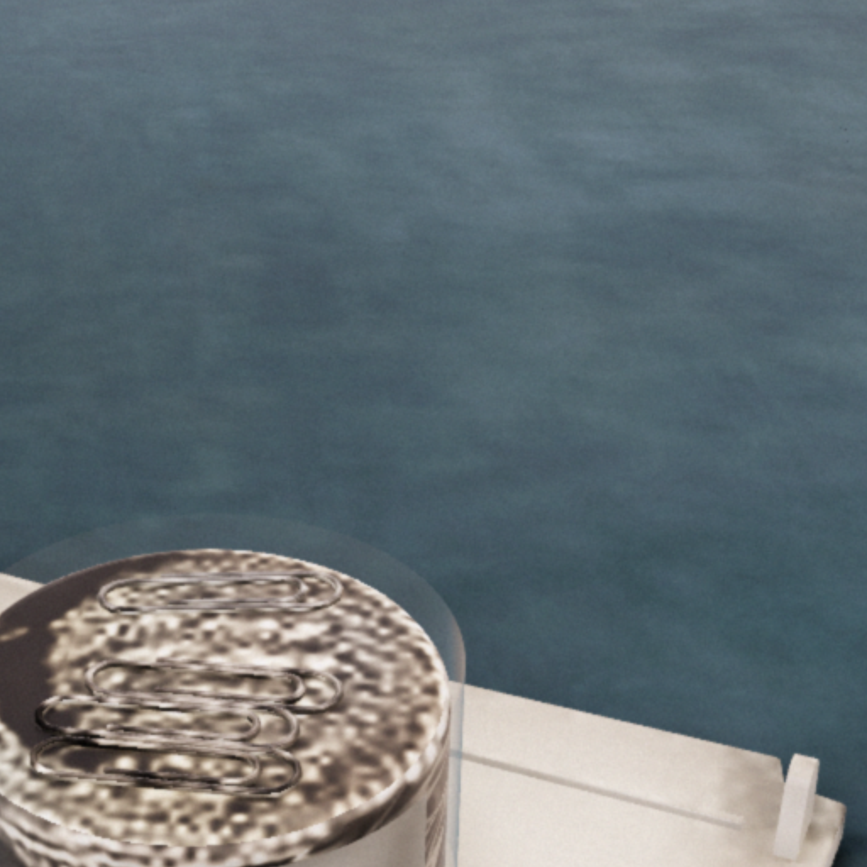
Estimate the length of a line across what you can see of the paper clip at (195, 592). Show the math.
Real size ≈ 2.9 cm
Edge pixels: (96, 595), (343, 589)
Apparent size = √((343 - 96)² + (595 - 589)²) = 247 px
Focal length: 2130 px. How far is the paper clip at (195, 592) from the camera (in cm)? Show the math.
Depth = focal length · real size / apparent size = 2130 · 2.9 / 247 = 25.0 cm
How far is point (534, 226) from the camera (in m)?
0.428
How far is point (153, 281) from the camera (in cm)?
40.7
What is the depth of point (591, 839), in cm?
25.8
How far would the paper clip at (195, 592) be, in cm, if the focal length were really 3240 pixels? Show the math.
Depth = focal length · real size / apparent size = 3240 · 2.9 / 247 = 38.0 cm
